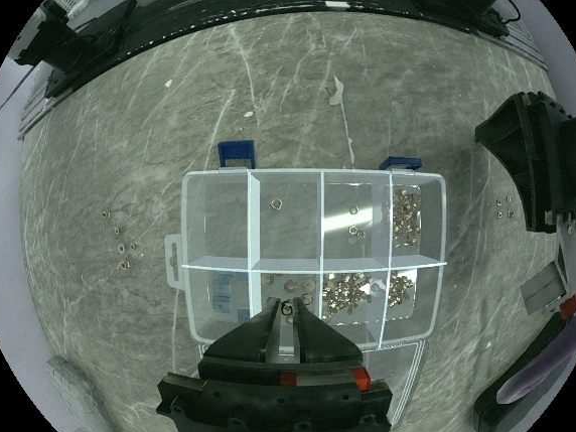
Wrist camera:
1. How much distance separates the camera from the spot at pixel (364,107)? I need it in mm. Digits only.
179
2. How distant is the spot at pixel (442,29) from the spot at pixel (116,240)? I need it in mm. Digits only.
480
3. At what distance from the camera does the spot at pixel (442,29) appear? I need it in mm. Digits only.
170
4. So how far away from us is the spot at pixel (116,240) in this picture? I need it in mm. Digits only.
192
